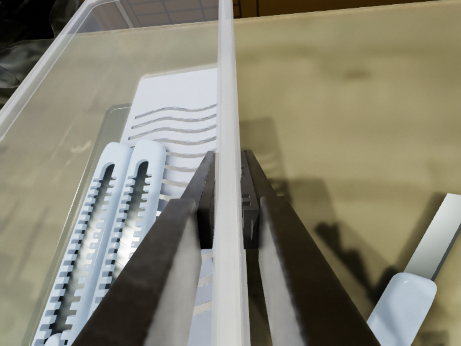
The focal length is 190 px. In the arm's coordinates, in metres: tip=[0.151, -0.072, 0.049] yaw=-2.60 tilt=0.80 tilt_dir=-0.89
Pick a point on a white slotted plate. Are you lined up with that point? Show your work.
White slotted plate: at (148, 101)
Going straight down, the gripper lands at: (247, 207)
Gap right in the picture: about -0.079 m
Gap up in the picture: about 0.087 m
Picture right, in the arm's axes = (cos(yaw), sin(yaw)) = (cos(-2.60), sin(-2.60)) = (-0.857, -0.516)
Picture up, in the arm's axes = (-sin(yaw), cos(yaw)) = (0.516, -0.857)
Move = gap right * picture right + gap up * picture up = -0.079 * (-0.857, -0.516) + 0.087 * (0.516, -0.857) = (0.113, -0.034) m
Goal = tip + move = (0.151, -0.072) + (0.113, -0.034) = (0.264, -0.106) m
Length of the move = sqrt(0.113^2 + (-0.034)^2) = 0.118 m
Lined up (within 0.02 m)? 0.118 >= 0.02, so no
